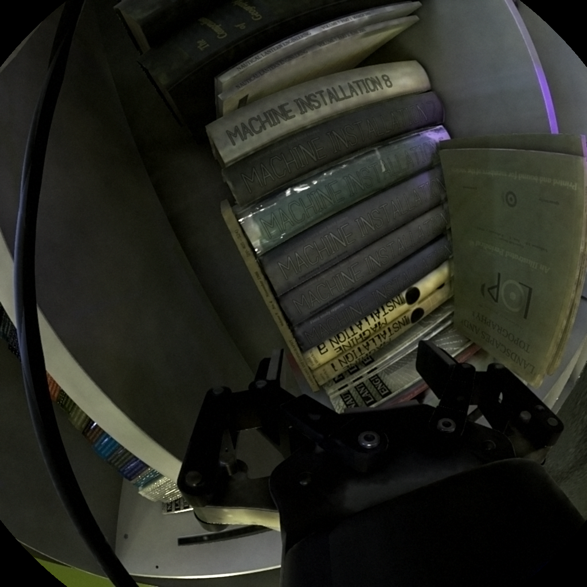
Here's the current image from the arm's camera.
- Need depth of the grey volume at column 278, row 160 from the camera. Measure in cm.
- Roughly 19.2 centimeters.
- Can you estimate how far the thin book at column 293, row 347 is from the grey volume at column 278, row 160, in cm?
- My estimate is 18.4 centimeters.
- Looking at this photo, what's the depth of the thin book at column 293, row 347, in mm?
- About 267 millimeters from the camera.
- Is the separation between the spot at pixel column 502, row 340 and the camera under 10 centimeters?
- no
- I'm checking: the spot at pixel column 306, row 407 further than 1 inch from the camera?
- yes
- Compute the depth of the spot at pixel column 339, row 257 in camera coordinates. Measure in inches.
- That's 9.5 inches.
